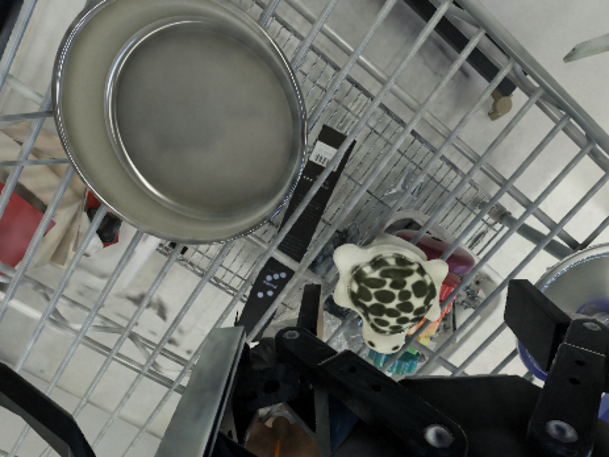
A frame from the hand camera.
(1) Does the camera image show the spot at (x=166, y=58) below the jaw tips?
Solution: No
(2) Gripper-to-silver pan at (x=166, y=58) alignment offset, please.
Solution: Left by 108 millimetres, up by 101 millimetres
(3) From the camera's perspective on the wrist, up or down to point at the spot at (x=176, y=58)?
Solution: Up
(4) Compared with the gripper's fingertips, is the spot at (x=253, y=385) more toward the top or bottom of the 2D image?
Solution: Bottom
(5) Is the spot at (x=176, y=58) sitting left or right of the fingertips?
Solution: Left
